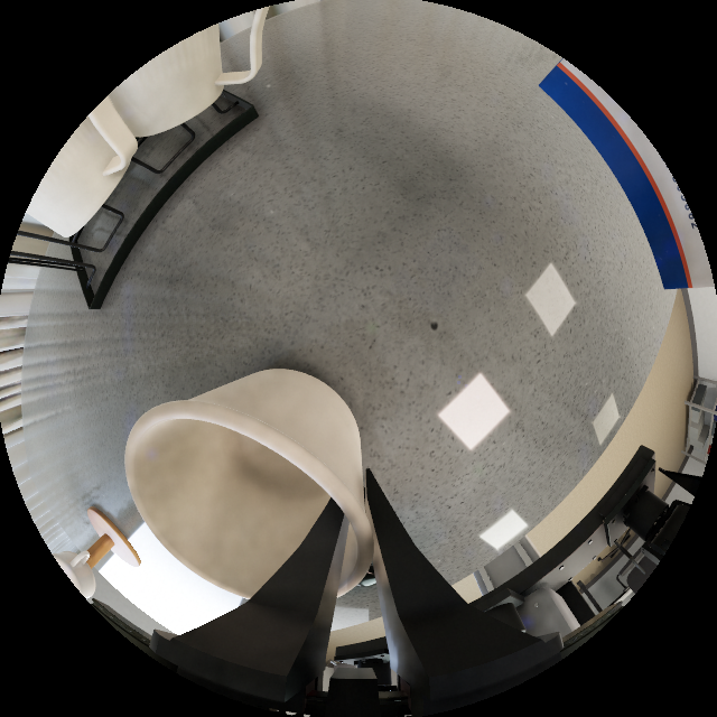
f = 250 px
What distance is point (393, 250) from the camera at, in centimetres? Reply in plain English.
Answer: The camera is separated from point (393, 250) by 14.0 cm.
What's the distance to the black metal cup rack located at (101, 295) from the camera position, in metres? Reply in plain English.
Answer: The distance between the lens and the black metal cup rack located at (101, 295) is 0.135 m.
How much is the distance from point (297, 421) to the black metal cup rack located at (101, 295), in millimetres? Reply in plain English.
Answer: Measured point to point, point (297, 421) and the black metal cup rack located at (101, 295) are 236 mm apart.
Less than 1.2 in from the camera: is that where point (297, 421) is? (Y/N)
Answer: N.
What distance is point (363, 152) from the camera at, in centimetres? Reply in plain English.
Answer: The distance from the camera to point (363, 152) is 13.0 cm.
